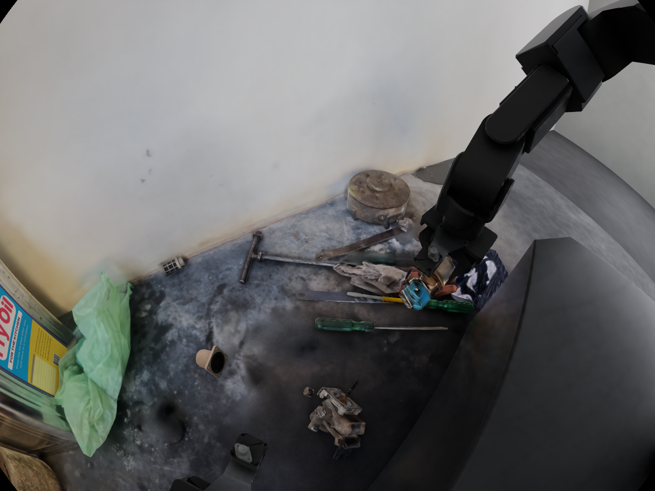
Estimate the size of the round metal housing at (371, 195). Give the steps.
True size ≈ 14.6 cm
Edges: (348, 187), (405, 207)
Apparent size = √((405 − 348)² + (207 − 187)²) = 60 px
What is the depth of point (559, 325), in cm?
18.6
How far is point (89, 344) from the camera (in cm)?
30.5
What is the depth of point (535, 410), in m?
0.136
